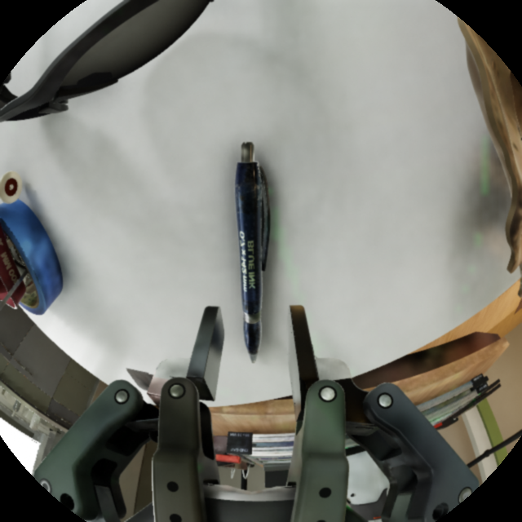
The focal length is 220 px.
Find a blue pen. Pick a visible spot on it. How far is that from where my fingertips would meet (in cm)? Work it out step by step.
Where the fingertips would meet: pixel (254, 319), depth ≈ 9.9 cm
Blue pen: pixel (252, 292), depth ≈ 10.6 cm
Forward = object depth - fingertip depth = 10.6 - 9.9 = 0.7 cm
Right of the fingertips ≈ -0.1 cm
Down from the fingertips ≈ -1.2 cm
Straight-line distance = sqrt(forward^2 + right^2 + down^2) = sqrt(0.7^2 + (-0.1)^2 + (-1.2)^2) = 1.4 cm
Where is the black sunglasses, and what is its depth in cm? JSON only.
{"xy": [168, 33], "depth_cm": 4.0}
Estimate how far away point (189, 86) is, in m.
0.064
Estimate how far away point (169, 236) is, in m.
0.101
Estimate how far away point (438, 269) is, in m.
0.114
